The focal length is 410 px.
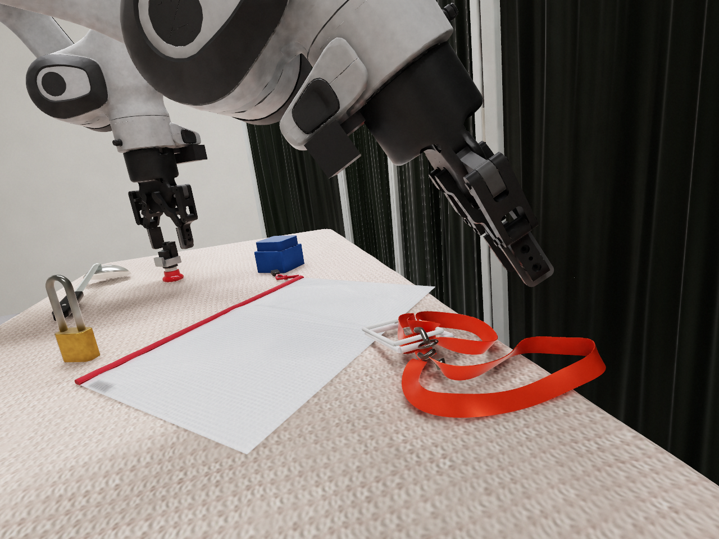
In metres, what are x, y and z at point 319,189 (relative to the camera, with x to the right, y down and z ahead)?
(-0.166, -0.336, 1.710)

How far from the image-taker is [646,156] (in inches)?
15.69

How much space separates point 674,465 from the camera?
202 millimetres

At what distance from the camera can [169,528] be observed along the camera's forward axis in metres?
0.201

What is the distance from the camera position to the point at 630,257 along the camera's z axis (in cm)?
43.4

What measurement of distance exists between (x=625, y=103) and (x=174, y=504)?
1.620ft

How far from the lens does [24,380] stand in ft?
1.278

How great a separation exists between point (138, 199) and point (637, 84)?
72.7cm

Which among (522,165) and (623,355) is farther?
(522,165)

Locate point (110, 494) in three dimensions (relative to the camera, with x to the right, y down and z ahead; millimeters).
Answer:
(-140, 126, 229)

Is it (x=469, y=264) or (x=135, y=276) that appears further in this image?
(x=135, y=276)

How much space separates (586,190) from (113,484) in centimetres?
50.1

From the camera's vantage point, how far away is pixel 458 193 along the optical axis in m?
0.280

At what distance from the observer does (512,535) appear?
6.94 inches

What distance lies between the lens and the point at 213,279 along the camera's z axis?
691mm

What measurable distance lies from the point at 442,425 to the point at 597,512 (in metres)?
0.090

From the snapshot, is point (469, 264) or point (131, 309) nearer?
point (131, 309)
